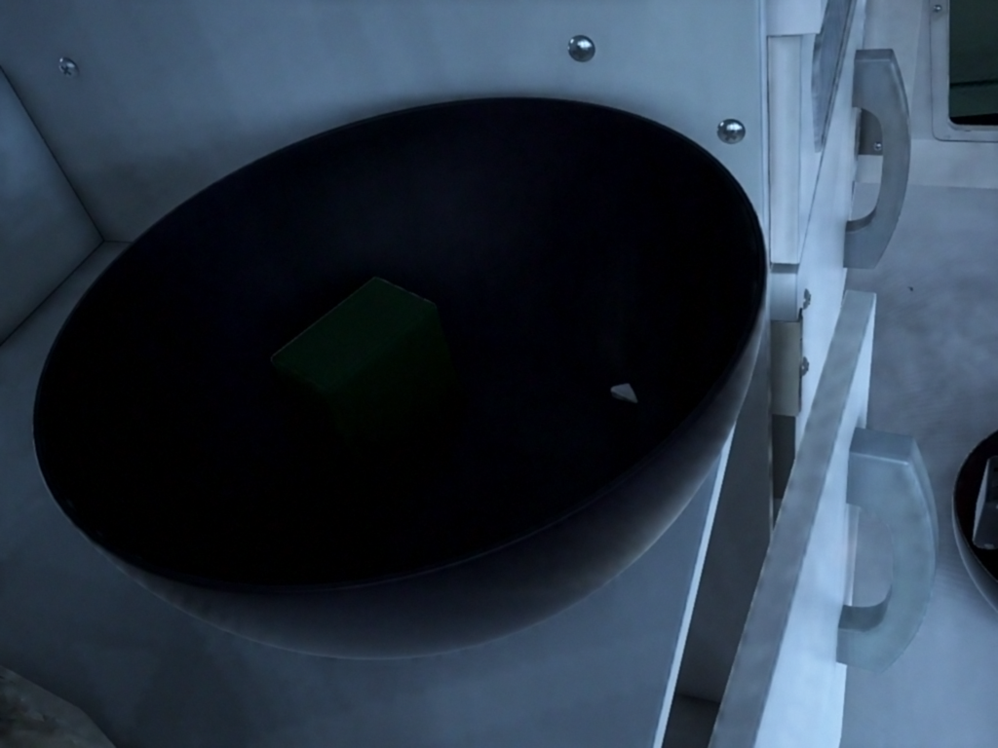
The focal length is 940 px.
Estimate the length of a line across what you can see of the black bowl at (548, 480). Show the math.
True size ~ 16.6 cm
Opposite edges: (55, 503), (767, 266)
Apparent size = sqrt((767 - 55)**2 + (503 - 266)**2) = 750 px
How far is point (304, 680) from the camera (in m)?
0.223
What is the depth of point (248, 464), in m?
0.267
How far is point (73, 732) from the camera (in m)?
0.187
